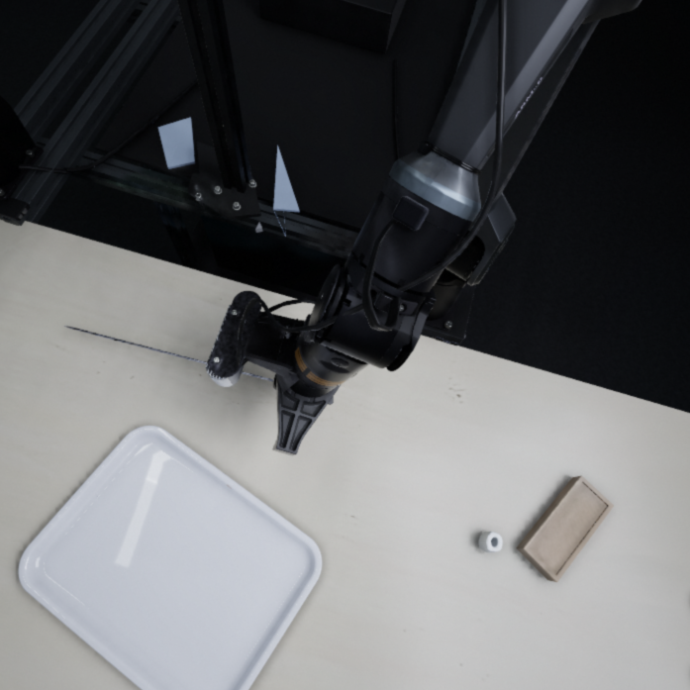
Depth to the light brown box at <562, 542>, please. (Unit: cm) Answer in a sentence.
From the lens, the light brown box at <562, 542> is about 48.6 cm away.
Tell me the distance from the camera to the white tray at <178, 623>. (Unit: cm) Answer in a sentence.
The z-distance from the camera to the white tray at <178, 623> is 44.1 cm.
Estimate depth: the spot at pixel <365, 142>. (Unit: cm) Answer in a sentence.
The z-distance from the camera to the spot at pixel <365, 142> is 73.0 cm.
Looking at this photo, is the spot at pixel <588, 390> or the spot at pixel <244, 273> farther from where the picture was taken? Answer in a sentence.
Seen from the camera, of the spot at pixel <588, 390> and the spot at pixel <244, 273> the further one is the spot at pixel <244, 273>.
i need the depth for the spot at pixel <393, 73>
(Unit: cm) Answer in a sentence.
In camera coordinates, the spot at pixel <393, 73> has a depth of 79.4 cm.
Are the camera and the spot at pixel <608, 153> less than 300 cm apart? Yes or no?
yes
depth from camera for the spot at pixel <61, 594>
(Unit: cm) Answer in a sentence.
From where the picture was taken, the spot at pixel <61, 594> is about 44.3 cm away.
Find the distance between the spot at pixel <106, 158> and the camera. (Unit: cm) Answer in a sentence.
From the lens, the spot at pixel <106, 158> is about 67.0 cm away.
